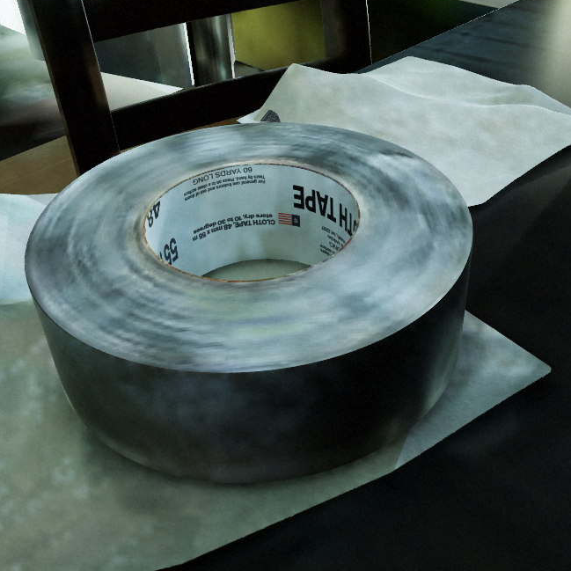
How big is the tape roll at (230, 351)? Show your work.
Physical size ~ 13.2 cm
Edges: (33, 302), (466, 302)
Size in pixels = 466 - 33 = 433 px
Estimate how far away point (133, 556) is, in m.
0.185
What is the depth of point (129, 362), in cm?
18.9
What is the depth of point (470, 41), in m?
0.535
